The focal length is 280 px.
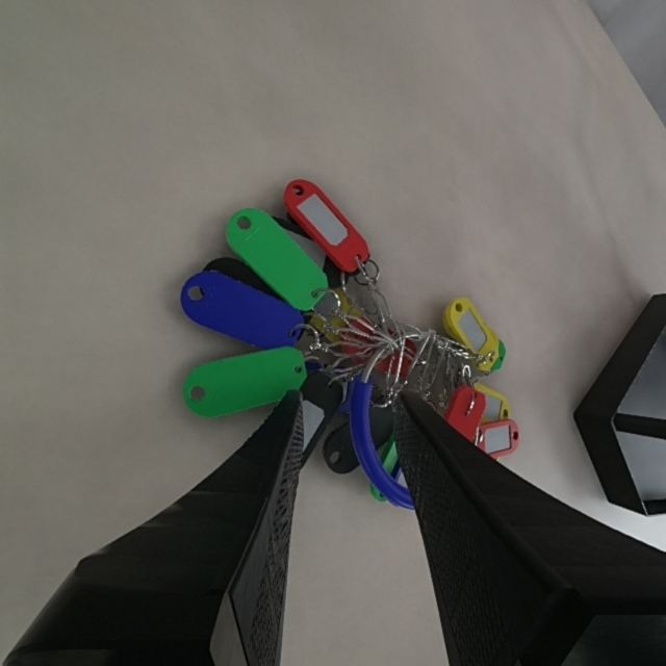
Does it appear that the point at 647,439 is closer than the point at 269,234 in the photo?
No

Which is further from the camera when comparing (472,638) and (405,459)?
(405,459)

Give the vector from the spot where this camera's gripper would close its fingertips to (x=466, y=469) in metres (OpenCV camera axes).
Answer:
(0.021, 0.000, -0.044)

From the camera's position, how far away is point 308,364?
12.5cm

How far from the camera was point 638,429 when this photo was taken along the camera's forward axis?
7.73 inches

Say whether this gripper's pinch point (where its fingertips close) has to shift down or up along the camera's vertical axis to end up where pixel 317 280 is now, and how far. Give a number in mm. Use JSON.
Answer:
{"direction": "up", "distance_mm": 51}

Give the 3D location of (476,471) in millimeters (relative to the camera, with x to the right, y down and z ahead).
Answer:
(29, 28, 57)

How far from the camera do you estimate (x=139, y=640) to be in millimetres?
27

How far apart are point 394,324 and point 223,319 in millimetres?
79

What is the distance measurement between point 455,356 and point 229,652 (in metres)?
0.15

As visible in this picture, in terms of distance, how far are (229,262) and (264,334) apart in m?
0.03

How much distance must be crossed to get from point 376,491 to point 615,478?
233mm

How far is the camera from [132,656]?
0.03m

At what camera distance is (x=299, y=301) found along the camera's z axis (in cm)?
11.7

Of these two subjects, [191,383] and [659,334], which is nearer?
[191,383]

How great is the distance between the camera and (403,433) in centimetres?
9.0

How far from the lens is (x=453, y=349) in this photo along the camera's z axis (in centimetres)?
15.3

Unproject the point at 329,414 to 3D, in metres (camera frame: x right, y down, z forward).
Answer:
(-0.002, 0.037, 0.124)

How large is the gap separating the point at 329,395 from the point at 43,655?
10.0 cm

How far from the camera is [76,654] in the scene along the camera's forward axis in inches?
1.08

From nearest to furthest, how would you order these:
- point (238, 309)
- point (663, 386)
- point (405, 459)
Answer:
point (405, 459) < point (238, 309) < point (663, 386)

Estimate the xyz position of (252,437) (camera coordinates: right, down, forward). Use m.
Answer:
(-0.020, 0.026, 0.069)

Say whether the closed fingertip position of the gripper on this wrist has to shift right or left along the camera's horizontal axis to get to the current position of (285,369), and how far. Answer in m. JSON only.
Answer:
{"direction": "left", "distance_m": 0.026}

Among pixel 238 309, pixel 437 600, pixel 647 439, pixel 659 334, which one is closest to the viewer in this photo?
pixel 437 600

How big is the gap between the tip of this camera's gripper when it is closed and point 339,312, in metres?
0.04

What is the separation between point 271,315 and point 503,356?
15.7 cm

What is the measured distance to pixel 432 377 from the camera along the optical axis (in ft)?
0.50
